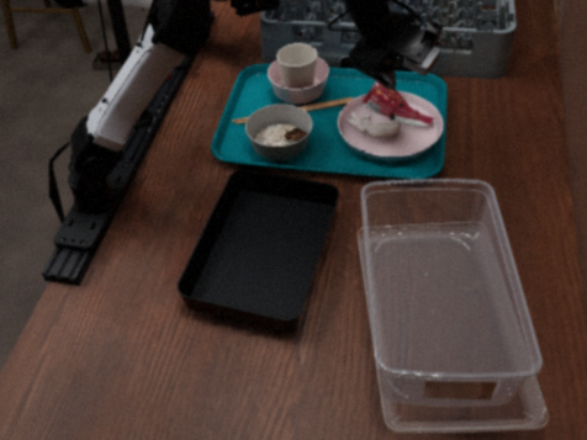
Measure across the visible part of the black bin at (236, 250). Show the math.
Actual size ≈ 18.6 cm
Edge pixels: (203, 228), (318, 265)
Apparent size = √((318 − 203)² + (265 − 228)²) = 121 px
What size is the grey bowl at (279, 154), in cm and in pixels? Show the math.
Actual size ≈ 11.5 cm
Edge pixels: (246, 132), (310, 132)
Apparent size = 310 − 246 = 64 px
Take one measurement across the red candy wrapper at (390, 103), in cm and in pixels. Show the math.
Actual size ≈ 12.7 cm
Edge pixels: (368, 92), (430, 123)
Apparent size = √((430 − 368)² + (123 − 92)²) = 69 px
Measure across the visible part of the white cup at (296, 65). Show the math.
Actual size ≈ 6.9 cm
Edge pixels: (278, 65), (315, 65)
Apparent size = 315 − 278 = 37 px
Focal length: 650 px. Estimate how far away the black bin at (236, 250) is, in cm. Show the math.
Depth = focal length × actual size / apparent size = 650 × 18.6 / 121 = 99.9 cm
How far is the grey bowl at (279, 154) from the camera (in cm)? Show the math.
Depth = focal length × actual size / apparent size = 650 × 11.5 / 64 = 116.8 cm
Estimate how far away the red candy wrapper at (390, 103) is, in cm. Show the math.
Depth = focal length × actual size / apparent size = 650 × 12.7 / 69 = 119.6 cm
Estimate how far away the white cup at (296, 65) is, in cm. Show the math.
Depth = focal length × actual size / apparent size = 650 × 6.9 / 37 = 121.2 cm
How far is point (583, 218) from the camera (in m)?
0.961
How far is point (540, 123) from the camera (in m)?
1.172
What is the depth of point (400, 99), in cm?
119.8
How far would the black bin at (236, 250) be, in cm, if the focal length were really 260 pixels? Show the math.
Depth = focal length × actual size / apparent size = 260 × 18.6 / 121 = 40.0 cm
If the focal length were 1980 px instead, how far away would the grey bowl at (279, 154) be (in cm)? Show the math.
Depth = focal length × actual size / apparent size = 1980 × 11.5 / 64 = 355.8 cm
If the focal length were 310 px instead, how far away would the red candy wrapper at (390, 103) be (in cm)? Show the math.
Depth = focal length × actual size / apparent size = 310 × 12.7 / 69 = 57.1 cm
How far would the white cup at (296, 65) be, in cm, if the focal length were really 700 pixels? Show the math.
Depth = focal length × actual size / apparent size = 700 × 6.9 / 37 = 130.5 cm
